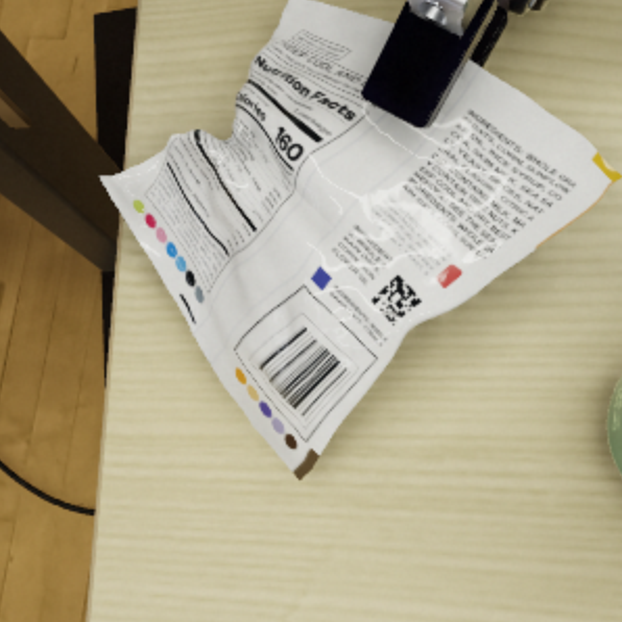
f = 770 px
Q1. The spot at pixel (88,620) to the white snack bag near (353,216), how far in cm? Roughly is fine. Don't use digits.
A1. sixteen centimetres

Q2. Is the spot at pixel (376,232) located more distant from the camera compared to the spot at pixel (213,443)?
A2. no

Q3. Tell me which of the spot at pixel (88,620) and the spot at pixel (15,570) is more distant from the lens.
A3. the spot at pixel (15,570)

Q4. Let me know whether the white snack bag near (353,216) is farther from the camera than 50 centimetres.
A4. no

